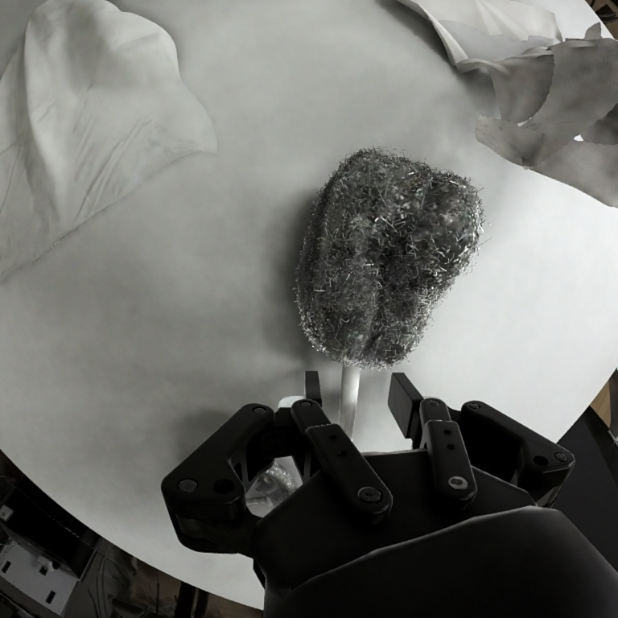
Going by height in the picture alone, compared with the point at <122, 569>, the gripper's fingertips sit higher.
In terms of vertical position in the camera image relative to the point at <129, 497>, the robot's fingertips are further up.
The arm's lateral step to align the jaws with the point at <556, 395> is 18.5 cm right.
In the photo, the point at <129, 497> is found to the left of the gripper.
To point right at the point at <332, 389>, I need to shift 1.1 cm left and 0.6 cm down.
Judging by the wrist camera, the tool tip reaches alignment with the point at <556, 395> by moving down.
